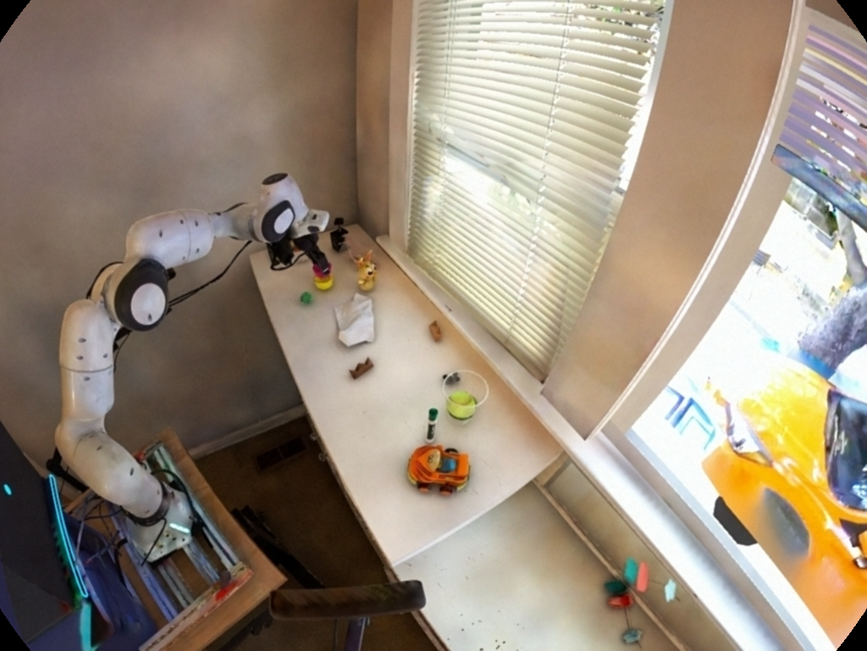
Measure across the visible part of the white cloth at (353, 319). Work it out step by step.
Real size ≈ 10.3 cm
Endpoints: (338, 322), (373, 316)
Size in the image = √((373 - 338)² + (322 - 316)²) = 36 px
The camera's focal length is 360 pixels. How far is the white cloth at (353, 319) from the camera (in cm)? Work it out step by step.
Distance = focal length · real size / size in the image = 360 · 10.3 / 36 = 103.0 cm
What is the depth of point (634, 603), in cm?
62.8
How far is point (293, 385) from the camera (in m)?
1.792
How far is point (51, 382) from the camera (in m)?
0.878
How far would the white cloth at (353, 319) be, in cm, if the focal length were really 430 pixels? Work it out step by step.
Distance = focal length · real size / size in the image = 430 · 10.3 / 36 = 123.0 cm
